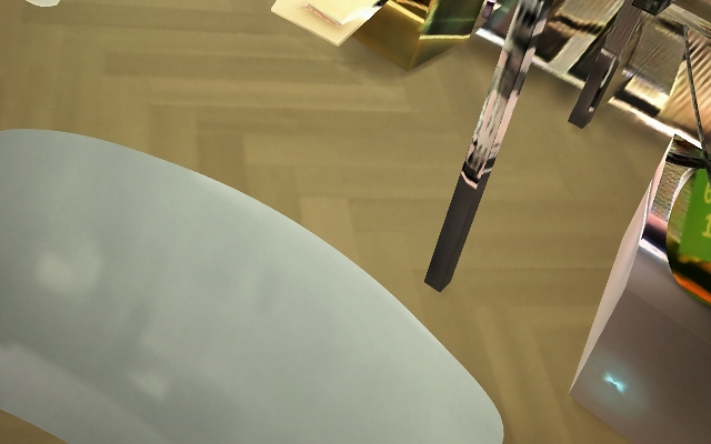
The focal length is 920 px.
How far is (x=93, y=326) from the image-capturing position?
0.73m

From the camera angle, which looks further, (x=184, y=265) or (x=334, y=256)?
(x=184, y=265)

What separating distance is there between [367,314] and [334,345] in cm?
3.6

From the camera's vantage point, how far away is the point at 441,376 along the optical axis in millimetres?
593

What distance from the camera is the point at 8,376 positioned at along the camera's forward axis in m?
0.77

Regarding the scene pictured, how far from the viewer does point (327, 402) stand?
2.128ft

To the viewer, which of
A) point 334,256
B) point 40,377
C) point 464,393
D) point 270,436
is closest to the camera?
point 464,393

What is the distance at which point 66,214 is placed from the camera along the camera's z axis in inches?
27.74

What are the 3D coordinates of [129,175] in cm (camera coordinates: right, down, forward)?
(-16.8, -3.4, 68.2)

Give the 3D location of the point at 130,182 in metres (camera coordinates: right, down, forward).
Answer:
(-0.167, -0.029, 0.683)

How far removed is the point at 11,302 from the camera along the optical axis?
29.14 inches

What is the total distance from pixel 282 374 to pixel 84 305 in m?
0.18

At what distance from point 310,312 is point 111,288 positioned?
0.17 m

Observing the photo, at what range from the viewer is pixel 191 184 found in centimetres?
66.9

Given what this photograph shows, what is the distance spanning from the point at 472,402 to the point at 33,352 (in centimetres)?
37.8

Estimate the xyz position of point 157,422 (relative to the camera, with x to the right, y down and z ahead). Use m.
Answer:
(-0.158, 0.159, 0.731)

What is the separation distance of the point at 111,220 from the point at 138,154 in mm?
58

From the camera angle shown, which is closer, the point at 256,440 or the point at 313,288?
the point at 313,288

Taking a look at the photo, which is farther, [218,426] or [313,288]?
[218,426]

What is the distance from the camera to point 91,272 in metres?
0.71

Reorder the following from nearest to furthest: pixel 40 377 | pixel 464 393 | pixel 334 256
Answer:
pixel 464 393
pixel 334 256
pixel 40 377

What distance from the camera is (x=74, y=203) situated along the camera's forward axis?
70.0 cm
